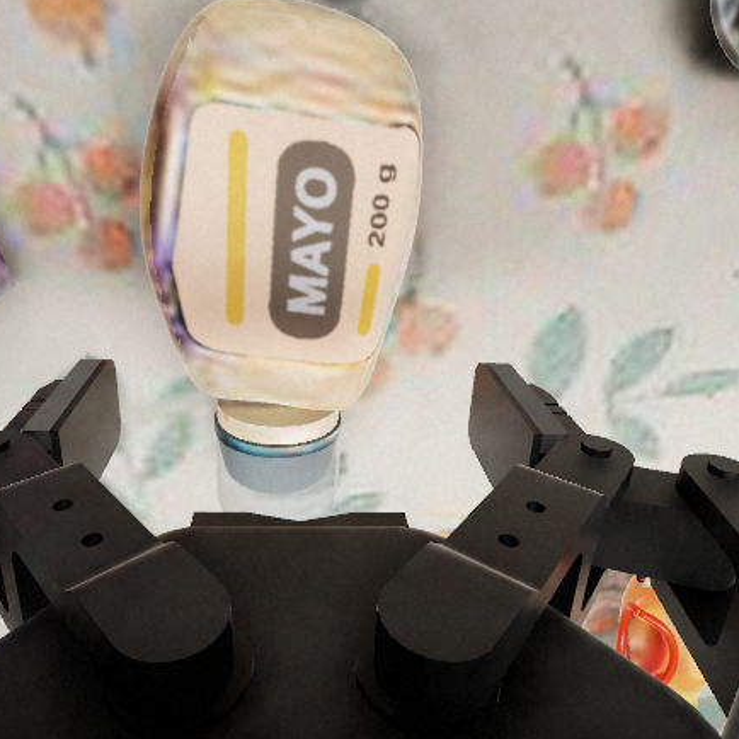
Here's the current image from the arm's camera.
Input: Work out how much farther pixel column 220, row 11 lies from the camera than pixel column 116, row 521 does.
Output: 76 millimetres
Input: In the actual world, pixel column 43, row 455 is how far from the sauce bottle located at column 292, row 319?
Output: 91 millimetres
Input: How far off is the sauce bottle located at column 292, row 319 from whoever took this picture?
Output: 178 millimetres
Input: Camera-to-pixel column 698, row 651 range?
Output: 101 millimetres
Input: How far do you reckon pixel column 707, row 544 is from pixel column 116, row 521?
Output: 91 millimetres
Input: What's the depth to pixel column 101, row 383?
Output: 130 millimetres
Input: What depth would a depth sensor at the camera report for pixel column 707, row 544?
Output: 106 millimetres
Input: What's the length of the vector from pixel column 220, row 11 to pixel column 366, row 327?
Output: 93 millimetres
